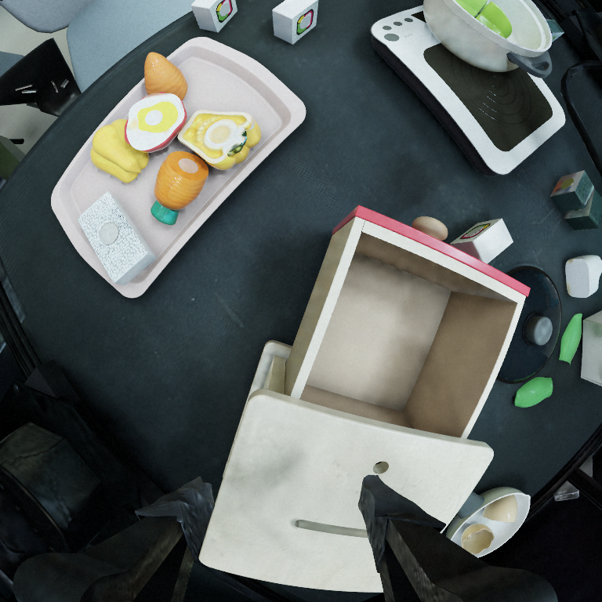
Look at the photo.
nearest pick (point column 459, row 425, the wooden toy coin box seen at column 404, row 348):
Point column 459, row 425.
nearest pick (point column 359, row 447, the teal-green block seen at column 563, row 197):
Point column 359, row 447.
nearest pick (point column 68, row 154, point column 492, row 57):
Point column 492, row 57.
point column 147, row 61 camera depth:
6.8 inches.
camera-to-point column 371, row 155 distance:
8.9 inches.
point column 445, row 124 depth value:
8.1 inches.
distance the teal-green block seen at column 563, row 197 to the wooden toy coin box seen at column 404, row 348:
9.1 inches.
